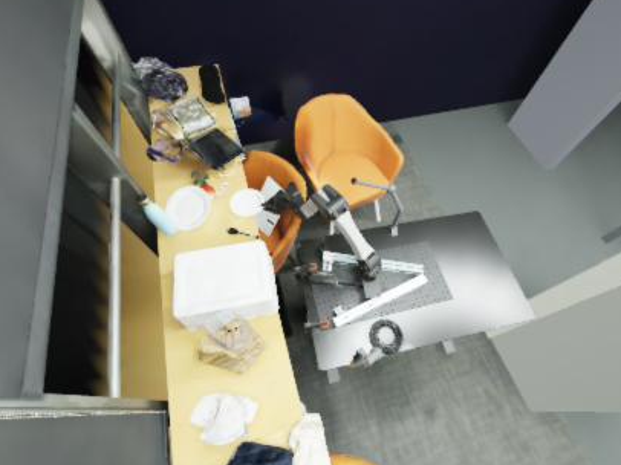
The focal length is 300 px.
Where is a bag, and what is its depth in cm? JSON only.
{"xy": [234, 357], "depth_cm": 107.8}
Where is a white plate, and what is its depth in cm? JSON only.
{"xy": [253, 204], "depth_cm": 154.1}
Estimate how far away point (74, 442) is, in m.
0.696
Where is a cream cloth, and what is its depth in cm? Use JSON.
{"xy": [309, 445], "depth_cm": 104.2}
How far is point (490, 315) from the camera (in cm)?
133.2
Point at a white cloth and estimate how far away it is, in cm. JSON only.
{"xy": [221, 419], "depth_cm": 103.7}
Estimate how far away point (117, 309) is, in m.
1.081
